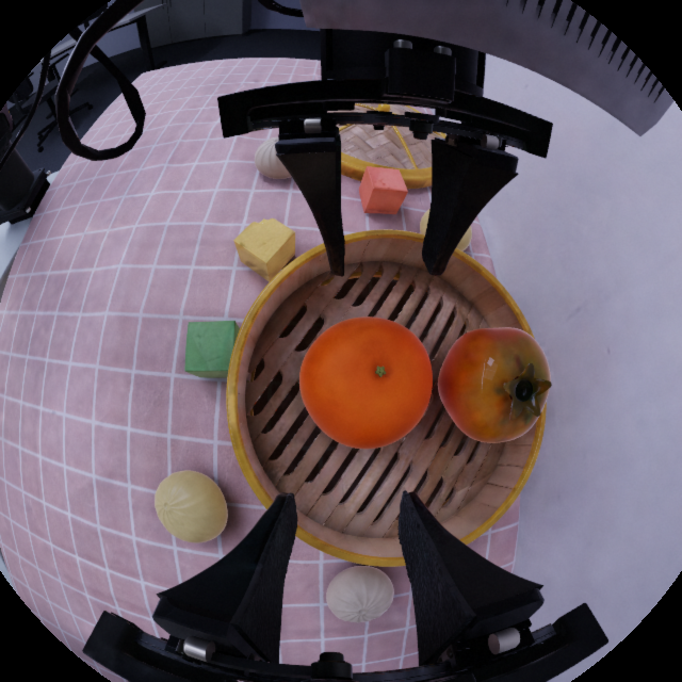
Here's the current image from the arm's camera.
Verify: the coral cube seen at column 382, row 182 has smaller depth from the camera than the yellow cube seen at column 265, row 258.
No
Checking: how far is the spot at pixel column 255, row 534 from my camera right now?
About 0.074 m
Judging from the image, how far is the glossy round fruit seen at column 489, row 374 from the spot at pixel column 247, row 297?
About 0.184 m
